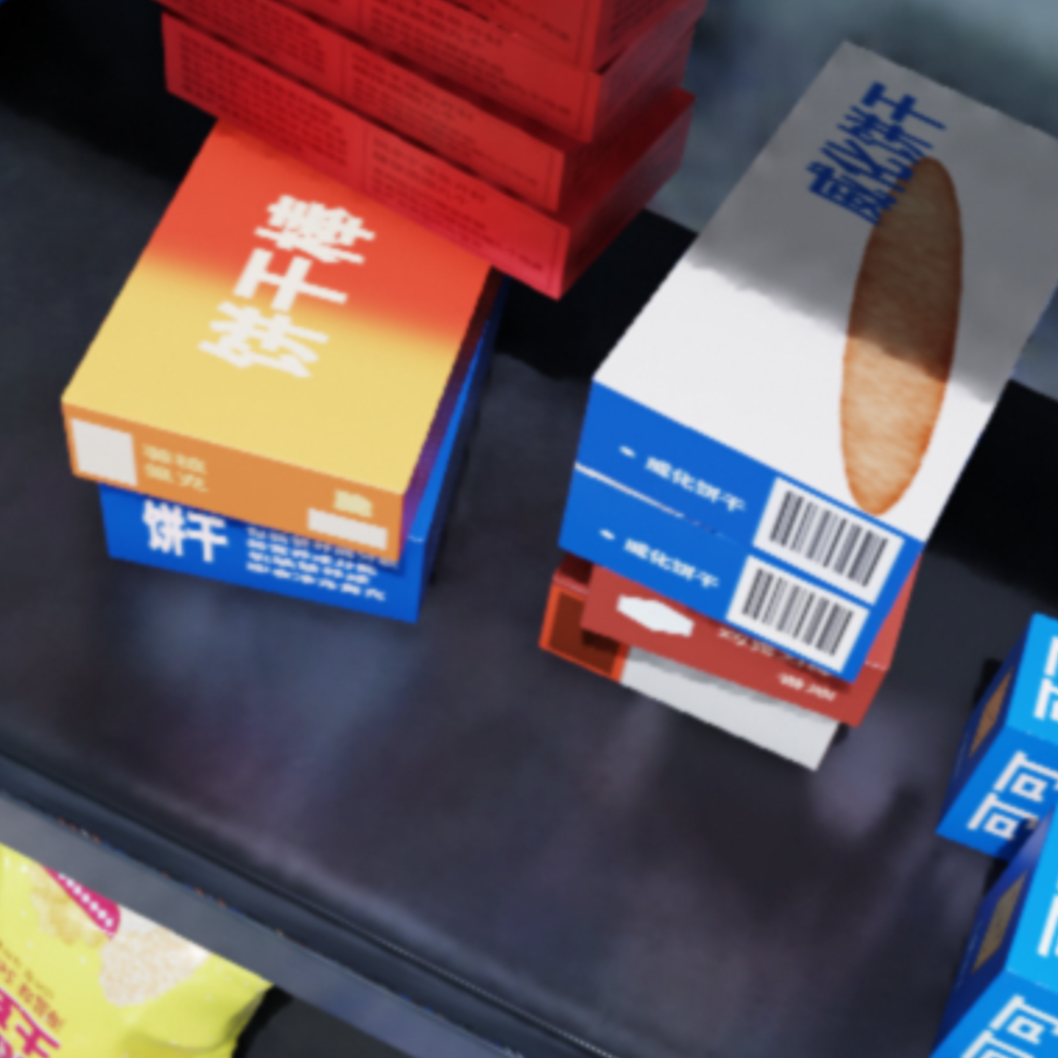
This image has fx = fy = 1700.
<question>Do you know how wide the orange box at (269, 266) is?</question>
<answer>Roughly 8.8 cm.</answer>
<question>teleop here, will the white biscuit box at (746, 353) fit between the pads at 6 cm open?</question>
<answer>no</answer>
<question>Find the real distance, not the image one, between the white biscuit box at (746, 353) and the orange box at (269, 266).</question>
<answer>Roughly 13.9 cm in a straight line.</answer>
